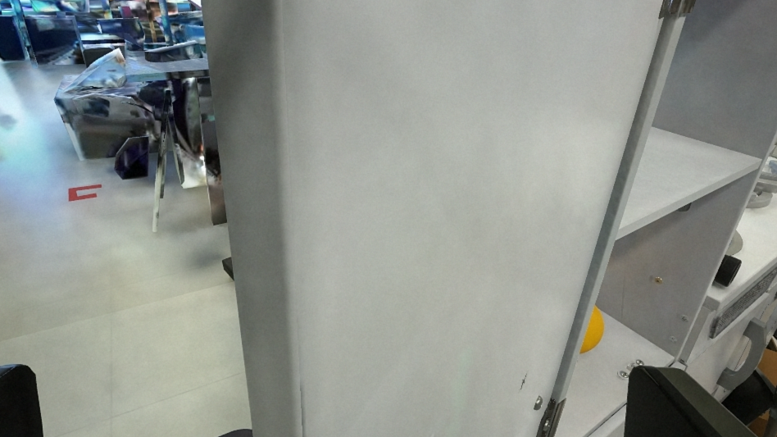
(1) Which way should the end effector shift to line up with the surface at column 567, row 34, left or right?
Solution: Right.
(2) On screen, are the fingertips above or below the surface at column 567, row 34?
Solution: Below.
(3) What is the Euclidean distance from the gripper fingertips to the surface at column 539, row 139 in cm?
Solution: 6.4 centimeters.
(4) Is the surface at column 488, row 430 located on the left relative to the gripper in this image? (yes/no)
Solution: No.
